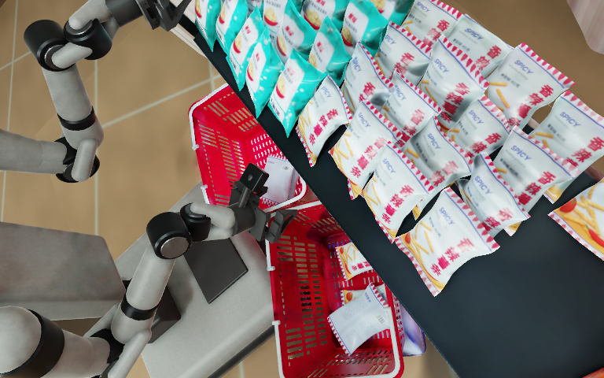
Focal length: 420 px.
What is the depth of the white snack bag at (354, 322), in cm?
101.2
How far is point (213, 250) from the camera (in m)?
1.146
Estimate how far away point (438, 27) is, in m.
0.690
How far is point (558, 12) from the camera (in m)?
1.102
